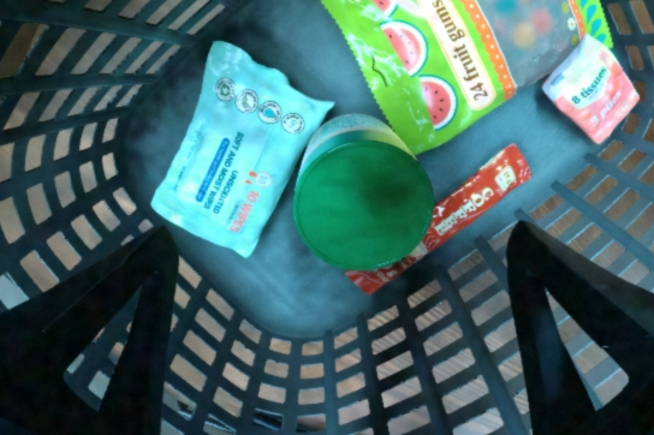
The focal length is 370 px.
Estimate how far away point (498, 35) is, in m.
0.196
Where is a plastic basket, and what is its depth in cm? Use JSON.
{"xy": [322, 311], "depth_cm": 28.6}
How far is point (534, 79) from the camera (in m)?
0.213
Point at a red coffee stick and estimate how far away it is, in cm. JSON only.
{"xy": [505, 165], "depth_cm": 24.2}
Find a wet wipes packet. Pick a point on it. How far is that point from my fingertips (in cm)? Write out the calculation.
Where the fingertips would meet: at (337, 243), depth: about 10.4 cm
Wet wipes packet: at (227, 155), depth: about 21.7 cm
Forward = object depth - fingertip depth = 21.7 - 10.4 = 11.3 cm
Right of the fingertips: about -7.0 cm
Down from the fingertips: about -2.8 cm
Total distance = sqrt(forward^2 + right^2 + down^2) = sqrt(11.3^2 + (-7.0)^2 + (-2.8)^2) = 13.6 cm
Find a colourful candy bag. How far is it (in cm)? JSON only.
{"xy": [461, 53], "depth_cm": 20.2}
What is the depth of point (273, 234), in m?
0.264
